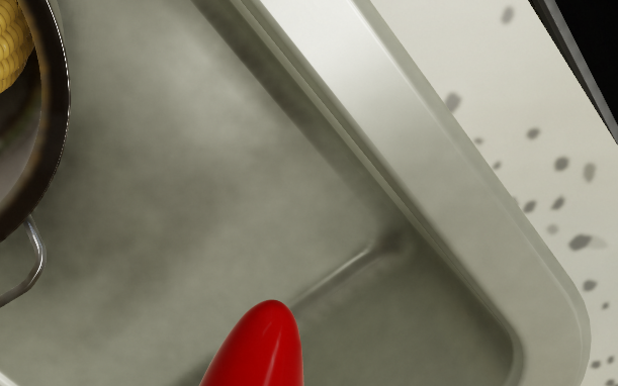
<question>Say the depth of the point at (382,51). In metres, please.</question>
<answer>0.140 m</answer>
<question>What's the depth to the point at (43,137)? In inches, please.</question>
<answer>6.3 in</answer>
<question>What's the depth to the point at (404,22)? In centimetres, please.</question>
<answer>14.4 cm</answer>
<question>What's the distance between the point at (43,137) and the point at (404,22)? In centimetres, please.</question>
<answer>8.1 cm</answer>
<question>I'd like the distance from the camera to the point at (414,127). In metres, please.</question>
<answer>0.148 m</answer>
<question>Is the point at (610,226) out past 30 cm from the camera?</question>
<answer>no</answer>
